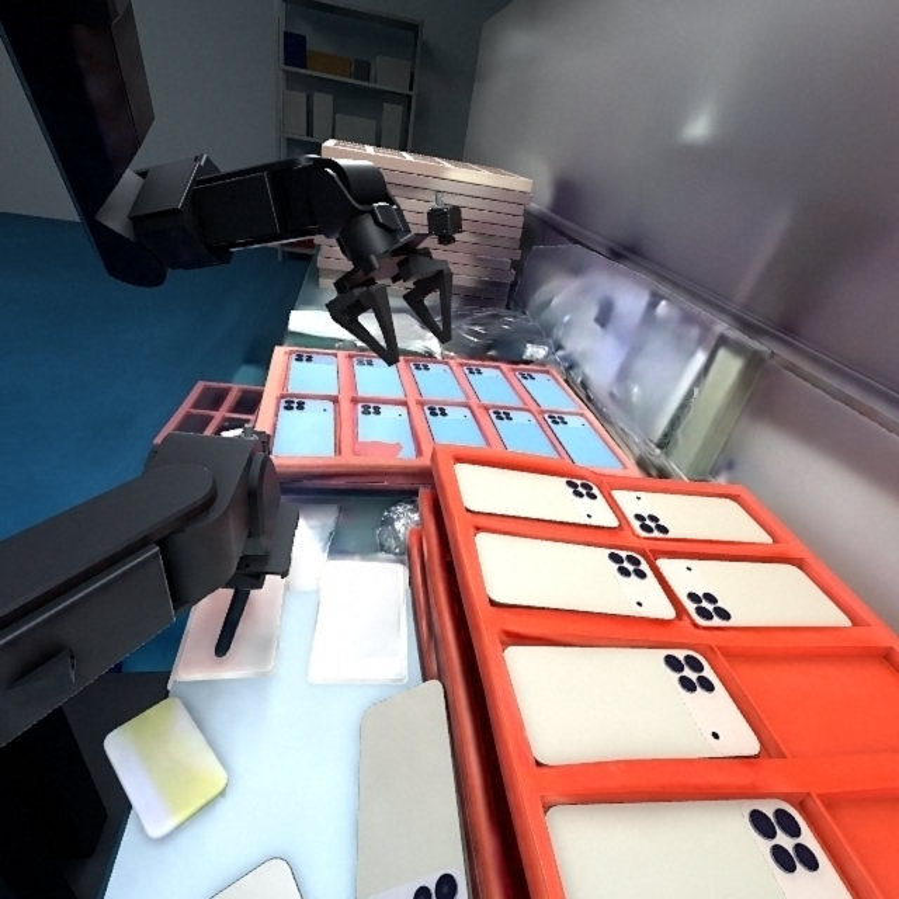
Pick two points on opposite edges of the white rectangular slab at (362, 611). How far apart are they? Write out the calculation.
Actual size ~ 7.0 cm
Edges: (329, 611), (400, 611)
Size in the image = 400 - 329 = 71 px
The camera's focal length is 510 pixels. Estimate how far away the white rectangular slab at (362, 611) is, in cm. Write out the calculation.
Distance = focal length * actual size / size in the image = 510 * 7.0 / 71 = 50.3 cm
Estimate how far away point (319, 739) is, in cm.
40.3
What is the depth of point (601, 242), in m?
1.129
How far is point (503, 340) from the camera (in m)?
1.141
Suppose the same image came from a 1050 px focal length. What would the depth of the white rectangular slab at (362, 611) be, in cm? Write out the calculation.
Distance = focal length * actual size / size in the image = 1050 * 7.0 / 71 = 103.5 cm
